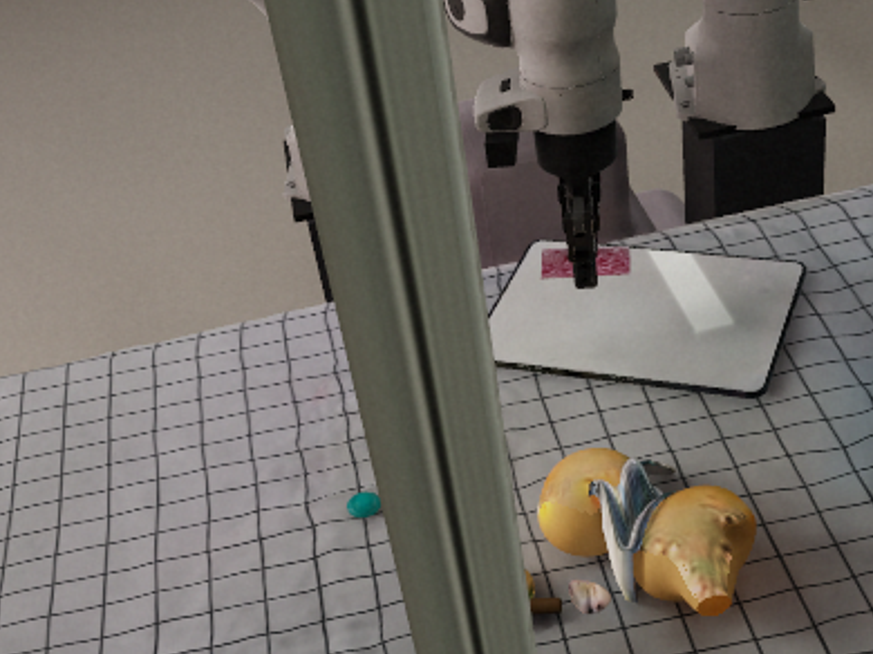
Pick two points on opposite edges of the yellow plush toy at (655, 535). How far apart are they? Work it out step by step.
True size ≈ 17.5 cm
Opposite edges: (541, 492), (740, 567)
Apparent size = √((740 - 541)² + (567 - 492)²) = 213 px
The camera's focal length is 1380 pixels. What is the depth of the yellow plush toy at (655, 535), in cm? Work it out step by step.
Depth = focal length · true size / apparent size = 1380 · 17.5 / 213 = 113.4 cm
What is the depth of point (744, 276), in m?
1.43
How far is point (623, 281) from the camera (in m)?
1.46
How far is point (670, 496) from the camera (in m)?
1.11
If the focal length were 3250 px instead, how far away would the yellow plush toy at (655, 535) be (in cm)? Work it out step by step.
Depth = focal length · true size / apparent size = 3250 · 17.5 / 213 = 267.0 cm
